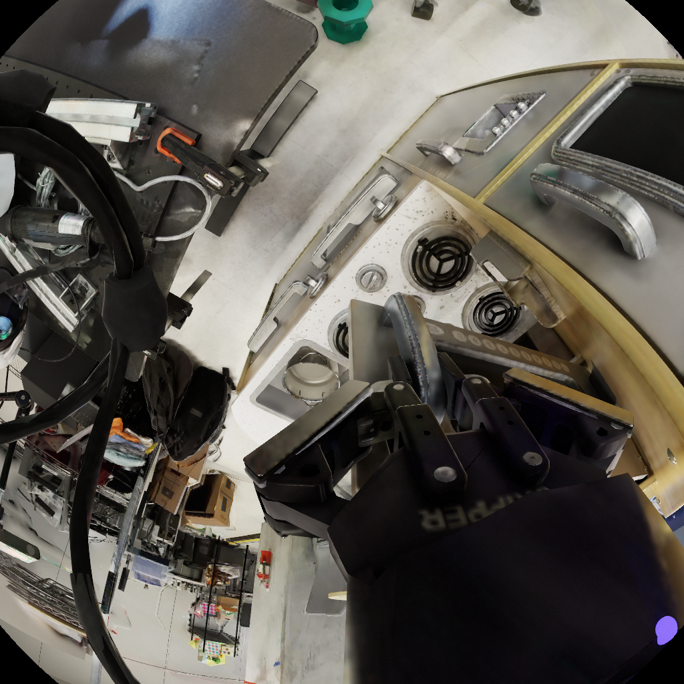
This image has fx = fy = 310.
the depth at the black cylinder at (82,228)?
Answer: 24.2 cm
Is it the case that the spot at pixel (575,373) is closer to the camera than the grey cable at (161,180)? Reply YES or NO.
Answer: NO
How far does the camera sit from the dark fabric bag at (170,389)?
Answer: 113.8 cm
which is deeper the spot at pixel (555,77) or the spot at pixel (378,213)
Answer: The spot at pixel (378,213)
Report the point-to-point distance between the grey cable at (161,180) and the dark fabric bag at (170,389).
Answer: 112.5 cm
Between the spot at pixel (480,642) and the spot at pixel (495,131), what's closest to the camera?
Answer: The spot at pixel (480,642)
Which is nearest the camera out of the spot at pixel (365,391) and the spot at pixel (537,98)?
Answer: The spot at pixel (365,391)
